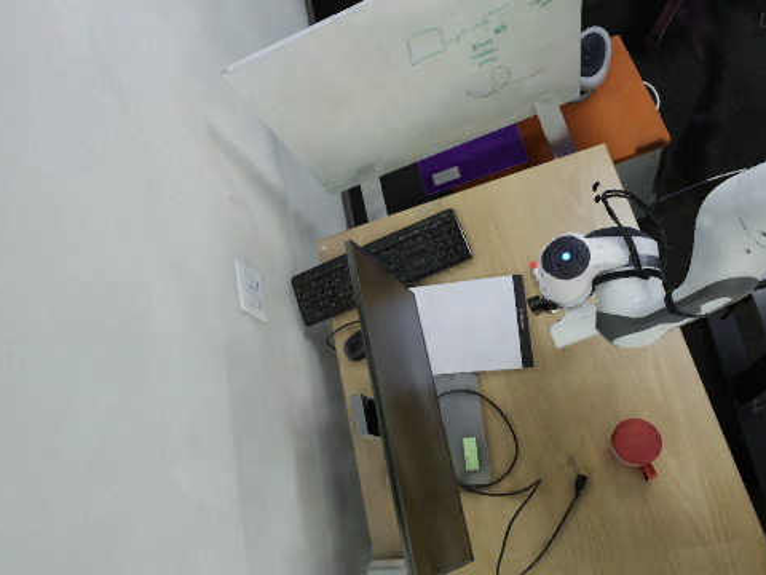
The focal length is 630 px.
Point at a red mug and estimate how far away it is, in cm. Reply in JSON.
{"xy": [642, 435], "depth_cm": 117.2}
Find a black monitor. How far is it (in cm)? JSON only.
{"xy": [410, 400], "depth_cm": 108.2}
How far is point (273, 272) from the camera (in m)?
1.544
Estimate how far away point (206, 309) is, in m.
1.171
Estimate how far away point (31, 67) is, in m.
0.883
